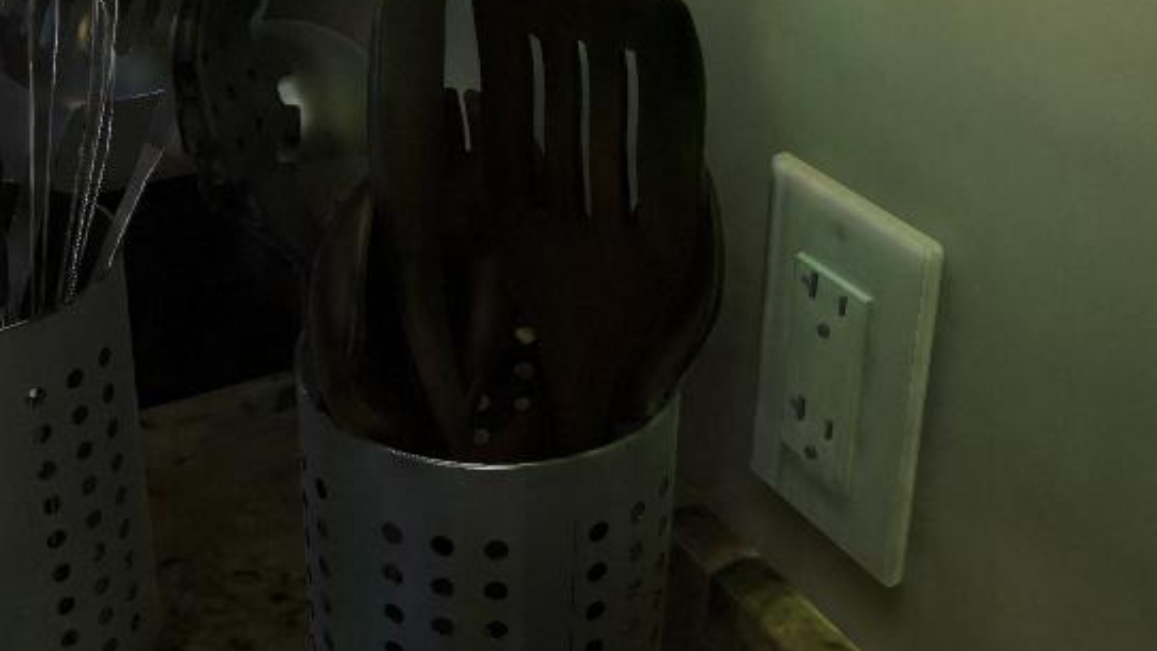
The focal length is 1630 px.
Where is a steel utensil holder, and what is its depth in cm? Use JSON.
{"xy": [536, 504], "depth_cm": 46.5}
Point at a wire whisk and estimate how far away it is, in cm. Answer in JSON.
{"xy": [105, 82], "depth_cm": 59.6}
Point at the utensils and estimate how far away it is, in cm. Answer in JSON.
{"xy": [402, 112], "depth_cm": 47.8}
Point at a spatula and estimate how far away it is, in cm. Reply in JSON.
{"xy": [573, 259], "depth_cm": 49.4}
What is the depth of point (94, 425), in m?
0.560
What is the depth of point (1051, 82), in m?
0.389
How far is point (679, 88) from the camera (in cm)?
45.7
